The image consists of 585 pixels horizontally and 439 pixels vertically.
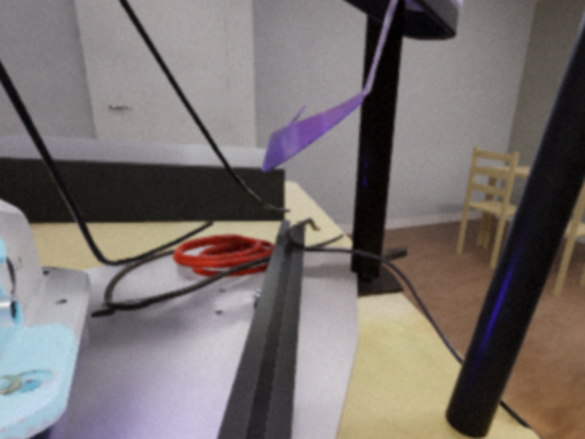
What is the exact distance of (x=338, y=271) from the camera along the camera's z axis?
401mm

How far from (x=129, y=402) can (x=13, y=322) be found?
0.248 ft

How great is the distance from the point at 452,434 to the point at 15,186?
0.619 metres

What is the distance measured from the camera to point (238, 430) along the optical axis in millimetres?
156

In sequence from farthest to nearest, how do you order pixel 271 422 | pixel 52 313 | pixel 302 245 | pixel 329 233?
1. pixel 329 233
2. pixel 302 245
3. pixel 52 313
4. pixel 271 422

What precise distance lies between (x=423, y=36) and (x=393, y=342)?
0.970 feet

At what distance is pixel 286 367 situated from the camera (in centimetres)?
19.4

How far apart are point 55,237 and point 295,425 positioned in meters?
0.470

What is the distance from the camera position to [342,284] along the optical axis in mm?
369

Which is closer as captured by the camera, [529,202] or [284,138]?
[529,202]

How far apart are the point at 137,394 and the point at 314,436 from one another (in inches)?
4.25

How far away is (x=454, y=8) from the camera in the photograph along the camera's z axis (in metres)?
0.317

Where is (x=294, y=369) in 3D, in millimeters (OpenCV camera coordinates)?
(4, 80, 192)

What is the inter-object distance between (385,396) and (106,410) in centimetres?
16.1

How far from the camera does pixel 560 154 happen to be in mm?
160

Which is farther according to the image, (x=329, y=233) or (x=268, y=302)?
(x=329, y=233)

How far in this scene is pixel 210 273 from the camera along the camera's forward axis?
391 millimetres

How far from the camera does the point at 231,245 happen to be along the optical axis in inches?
17.80

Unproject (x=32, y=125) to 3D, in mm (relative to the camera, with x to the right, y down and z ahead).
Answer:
(-157, -56, 290)

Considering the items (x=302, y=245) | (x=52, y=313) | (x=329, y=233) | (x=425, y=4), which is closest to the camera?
(x=52, y=313)

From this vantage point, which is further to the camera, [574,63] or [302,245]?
[302,245]

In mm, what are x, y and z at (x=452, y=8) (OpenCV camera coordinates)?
(144, -182, 313)

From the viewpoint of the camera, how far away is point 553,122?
166mm
